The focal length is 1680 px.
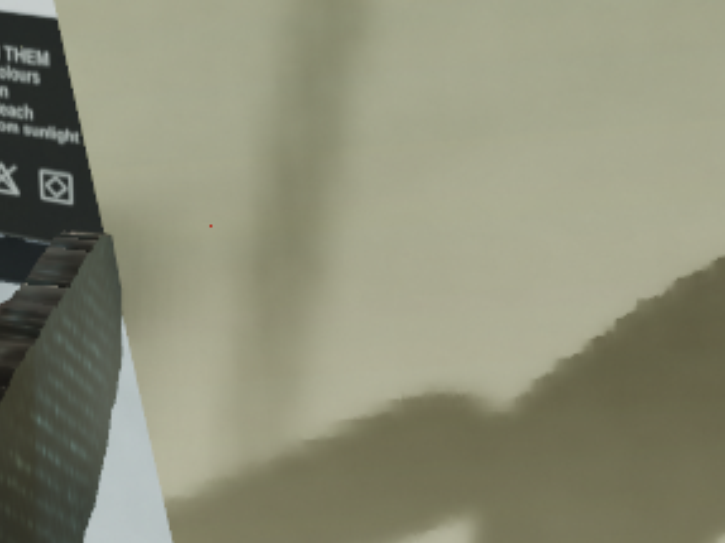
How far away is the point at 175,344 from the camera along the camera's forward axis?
141 millimetres

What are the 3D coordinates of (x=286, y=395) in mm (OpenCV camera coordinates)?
(-6, 10, 144)

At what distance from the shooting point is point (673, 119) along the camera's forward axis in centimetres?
12.9

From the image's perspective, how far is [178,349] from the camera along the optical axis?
14.1 cm

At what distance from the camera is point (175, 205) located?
5.23 inches

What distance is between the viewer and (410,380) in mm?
144

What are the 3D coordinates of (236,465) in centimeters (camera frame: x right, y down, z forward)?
(-1.1, 1.7, 14.9)

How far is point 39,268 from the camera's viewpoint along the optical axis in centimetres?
11.9

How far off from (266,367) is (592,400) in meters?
0.03

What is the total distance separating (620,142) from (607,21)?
1.1cm

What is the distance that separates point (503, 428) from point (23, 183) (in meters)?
0.15

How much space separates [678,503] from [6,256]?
168mm

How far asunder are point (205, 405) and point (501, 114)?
0.122 ft

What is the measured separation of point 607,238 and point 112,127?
40mm

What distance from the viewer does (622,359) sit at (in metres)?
0.14

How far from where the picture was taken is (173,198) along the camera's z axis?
132 millimetres

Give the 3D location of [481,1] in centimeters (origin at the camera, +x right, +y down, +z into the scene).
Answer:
(0.9, -2.0, 12.3)

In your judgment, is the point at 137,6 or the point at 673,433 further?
the point at 673,433

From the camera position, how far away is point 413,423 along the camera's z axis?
0.480 ft
